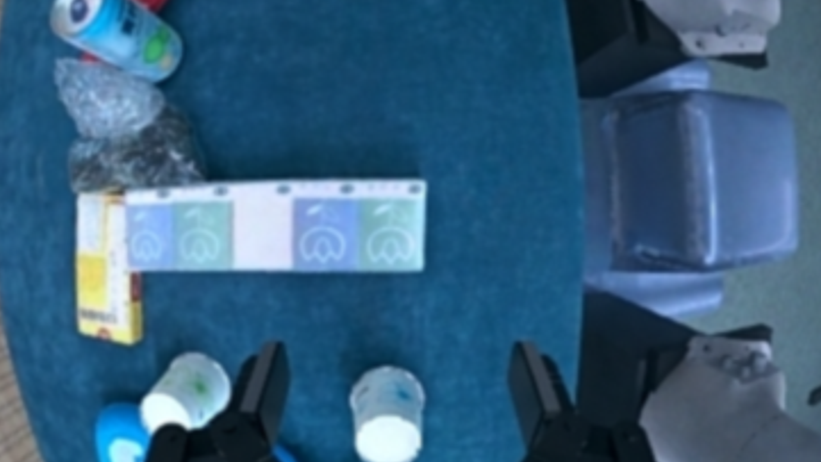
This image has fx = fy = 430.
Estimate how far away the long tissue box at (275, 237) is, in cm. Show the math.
Physical size ≈ 7.4 cm
Opposite edges: (275, 180), (275, 270)
Size in pixels = 270 - 180 = 90 px
Depth = focal length · physical size / size in pixels = 430 · 7.4 / 90 = 35.4 cm
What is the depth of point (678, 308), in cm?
75.5
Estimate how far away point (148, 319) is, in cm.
39.3
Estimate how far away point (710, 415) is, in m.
0.32
